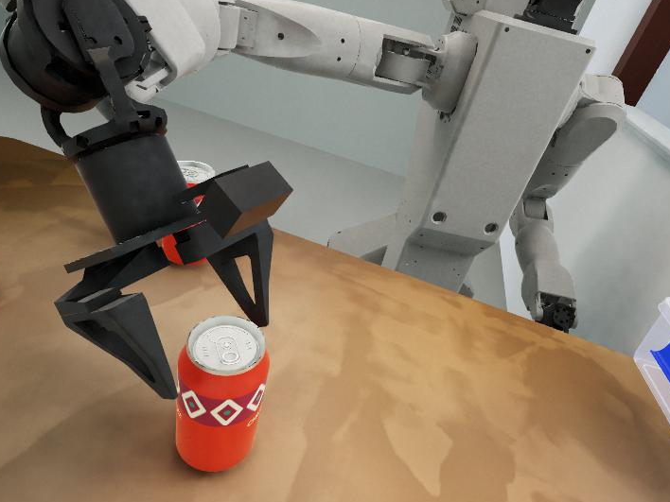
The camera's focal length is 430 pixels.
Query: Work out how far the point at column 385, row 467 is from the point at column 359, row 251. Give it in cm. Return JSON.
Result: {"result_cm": 94.3}
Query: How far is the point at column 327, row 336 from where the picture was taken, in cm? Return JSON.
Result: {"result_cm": 49.9}
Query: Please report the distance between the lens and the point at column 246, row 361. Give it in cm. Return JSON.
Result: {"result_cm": 29.5}
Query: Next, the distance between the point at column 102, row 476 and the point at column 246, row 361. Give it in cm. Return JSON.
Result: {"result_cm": 15.2}
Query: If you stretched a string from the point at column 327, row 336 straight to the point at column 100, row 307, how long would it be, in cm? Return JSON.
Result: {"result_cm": 29.8}
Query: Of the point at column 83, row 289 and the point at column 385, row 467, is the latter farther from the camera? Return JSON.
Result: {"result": true}
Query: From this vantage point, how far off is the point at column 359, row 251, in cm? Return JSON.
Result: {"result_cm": 130.3}
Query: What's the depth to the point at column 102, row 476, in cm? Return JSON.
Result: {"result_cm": 32.3}
